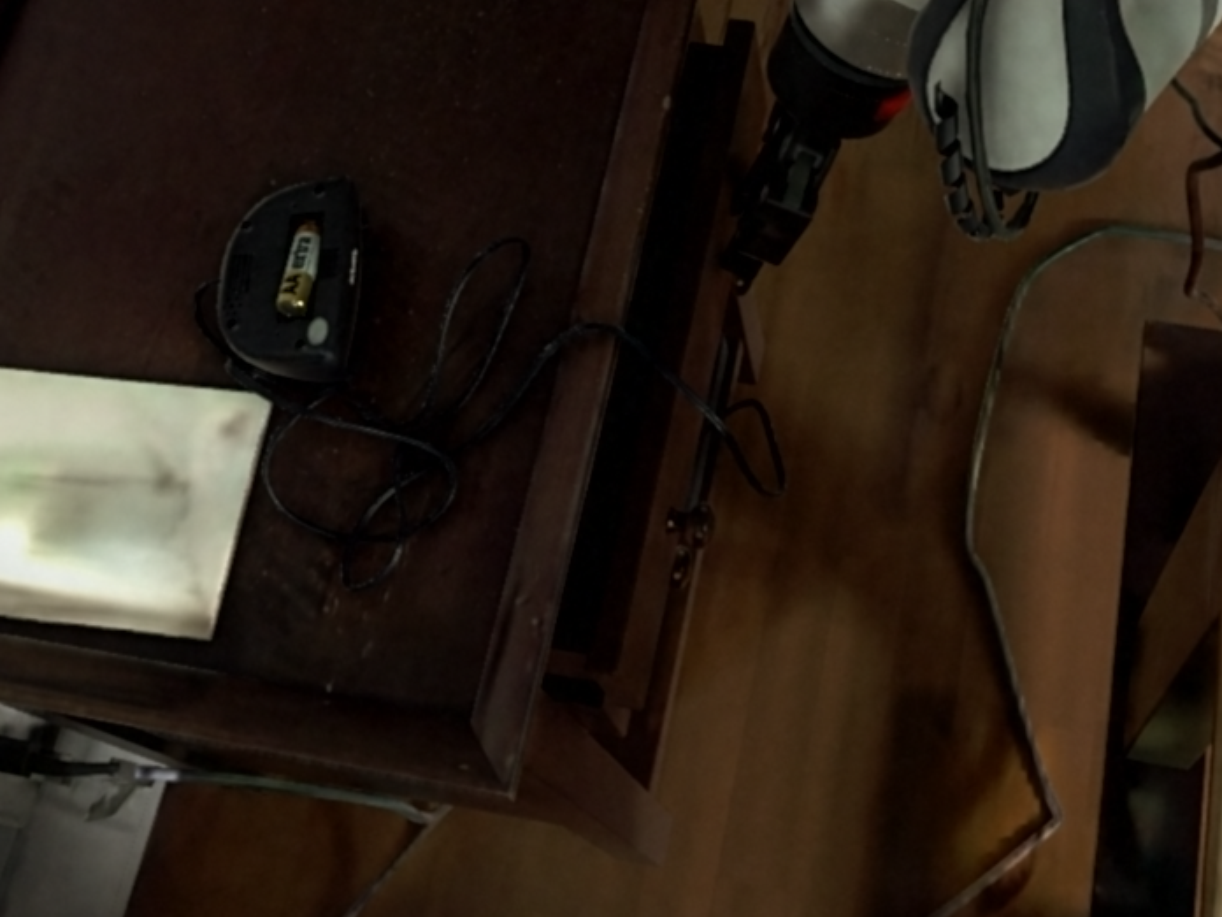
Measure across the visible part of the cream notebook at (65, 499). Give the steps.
True span ≈ 12.2 cm
Edge pixels: (52, 621), (79, 376)
Span in the image = √((79 - 52)² + (621 - 376)²) = 246 px
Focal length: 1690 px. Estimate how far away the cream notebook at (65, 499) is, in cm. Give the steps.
Distance from the camera = focal length × true span / span in the image = 1690 × 12.2 / 246 = 83.8 cm
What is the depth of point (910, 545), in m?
1.469
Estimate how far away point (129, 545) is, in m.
0.815
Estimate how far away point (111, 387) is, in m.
0.849
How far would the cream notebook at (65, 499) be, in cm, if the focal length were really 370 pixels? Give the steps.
Distance from the camera = focal length × true span / span in the image = 370 × 12.2 / 246 = 18.3 cm
